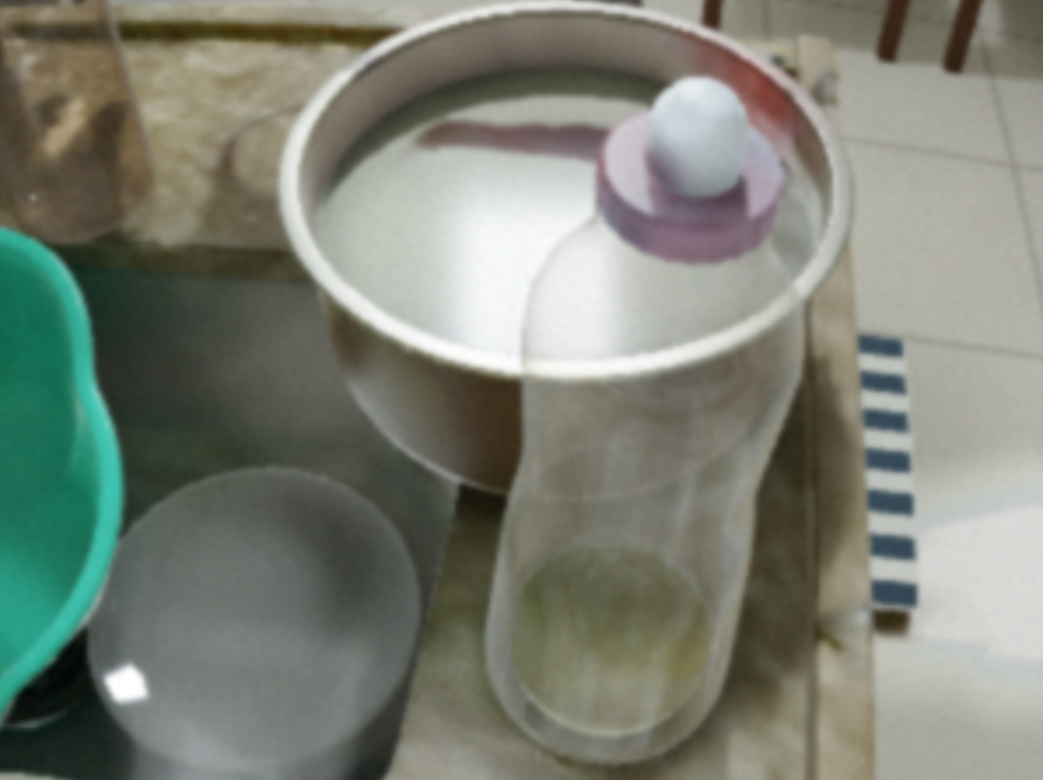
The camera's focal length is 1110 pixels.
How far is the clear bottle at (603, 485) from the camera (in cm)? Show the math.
Actual size ≈ 5.1 cm
Edges: (518, 472), (755, 510)
Apparent size = √((755 - 518)² + (510 - 472)²) = 240 px
Depth = focal length · actual size / apparent size = 1110 · 5.1 / 240 = 23.6 cm
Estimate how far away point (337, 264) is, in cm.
35.1
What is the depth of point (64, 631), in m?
0.372
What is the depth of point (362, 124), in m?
0.388
